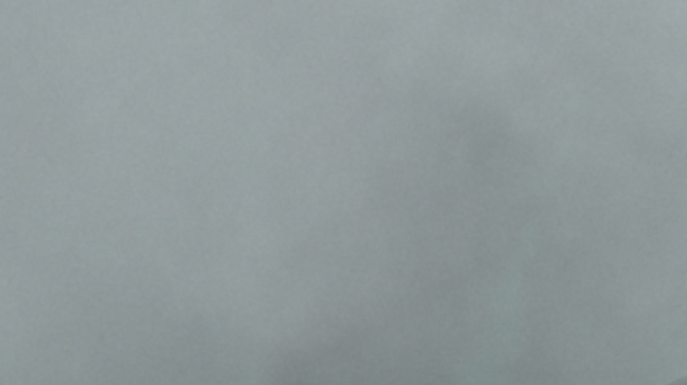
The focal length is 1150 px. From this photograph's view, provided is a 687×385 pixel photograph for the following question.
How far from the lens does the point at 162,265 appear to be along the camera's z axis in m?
0.12

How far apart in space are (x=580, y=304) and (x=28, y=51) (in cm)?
6.0

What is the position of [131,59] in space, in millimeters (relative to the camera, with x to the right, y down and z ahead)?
(-20, -13, 111)

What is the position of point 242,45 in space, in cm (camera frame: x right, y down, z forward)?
(-0.9, -1.4, 11.0)

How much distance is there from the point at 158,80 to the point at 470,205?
3.3 cm

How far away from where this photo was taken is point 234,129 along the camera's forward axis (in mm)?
113

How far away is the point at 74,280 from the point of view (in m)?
0.12

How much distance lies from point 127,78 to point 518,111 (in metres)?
0.04

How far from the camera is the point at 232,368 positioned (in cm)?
12.2

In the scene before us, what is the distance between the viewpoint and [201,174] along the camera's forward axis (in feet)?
0.38

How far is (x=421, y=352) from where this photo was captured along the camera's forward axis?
12.1 centimetres

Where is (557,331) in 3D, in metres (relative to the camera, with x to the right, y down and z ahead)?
(0.022, 0.015, 0.119)

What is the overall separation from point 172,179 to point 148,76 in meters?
0.01

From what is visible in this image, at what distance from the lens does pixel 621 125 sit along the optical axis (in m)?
0.11

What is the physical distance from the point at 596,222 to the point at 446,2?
0.088 feet

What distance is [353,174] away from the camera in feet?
0.37

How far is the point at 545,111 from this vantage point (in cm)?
11.1
